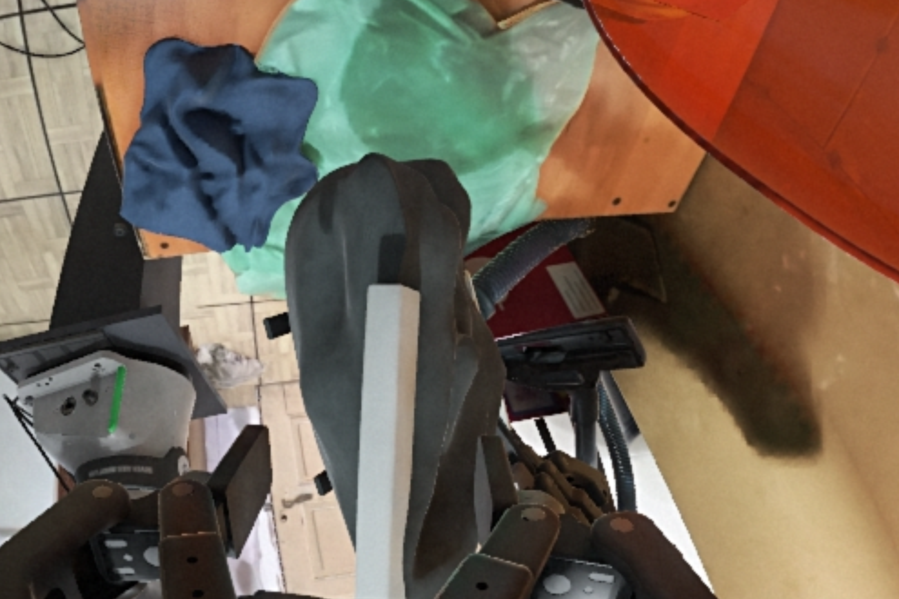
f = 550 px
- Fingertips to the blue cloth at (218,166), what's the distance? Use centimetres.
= 27.1
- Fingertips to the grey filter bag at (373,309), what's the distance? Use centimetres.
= 4.3
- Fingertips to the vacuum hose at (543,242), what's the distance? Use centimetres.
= 42.0
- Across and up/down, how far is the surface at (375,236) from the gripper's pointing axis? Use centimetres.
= 0.1 to the left; 6.1 up
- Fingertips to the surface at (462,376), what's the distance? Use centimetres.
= 4.6
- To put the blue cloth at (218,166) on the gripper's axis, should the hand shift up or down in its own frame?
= up
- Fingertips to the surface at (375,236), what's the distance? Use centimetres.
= 6.8
